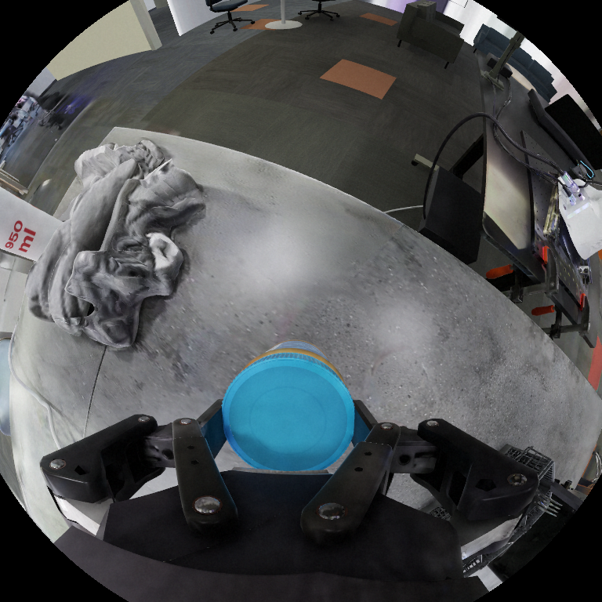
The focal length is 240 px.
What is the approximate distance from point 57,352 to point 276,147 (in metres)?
1.615

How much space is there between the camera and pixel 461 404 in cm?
27.7

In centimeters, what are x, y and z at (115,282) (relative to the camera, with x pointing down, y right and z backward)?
(-2.3, -22.8, -23.2)

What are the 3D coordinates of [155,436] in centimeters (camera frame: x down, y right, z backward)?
(5.5, -5.9, -7.4)

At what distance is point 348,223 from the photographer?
30.7cm

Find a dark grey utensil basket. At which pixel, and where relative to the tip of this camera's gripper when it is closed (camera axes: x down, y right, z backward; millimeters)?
(520, 455), offset (189, 372, -81)

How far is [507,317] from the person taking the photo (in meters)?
0.295

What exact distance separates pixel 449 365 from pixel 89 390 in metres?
0.571

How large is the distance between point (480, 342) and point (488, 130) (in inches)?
20.47

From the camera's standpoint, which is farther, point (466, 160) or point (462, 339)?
point (466, 160)

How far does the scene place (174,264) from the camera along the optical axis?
0.927 feet

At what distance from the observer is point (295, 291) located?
294mm

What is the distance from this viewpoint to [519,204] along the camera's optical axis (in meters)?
0.322

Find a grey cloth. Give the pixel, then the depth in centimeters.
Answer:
(116, 204), 23.7 centimeters

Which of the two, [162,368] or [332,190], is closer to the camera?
[162,368]

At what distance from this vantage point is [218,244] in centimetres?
30.0

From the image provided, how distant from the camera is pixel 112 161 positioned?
255mm

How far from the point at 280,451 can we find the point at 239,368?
0.181 meters

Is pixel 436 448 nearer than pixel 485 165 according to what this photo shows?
Yes

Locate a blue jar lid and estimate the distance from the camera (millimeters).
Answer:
(298, 404), 115 millimeters
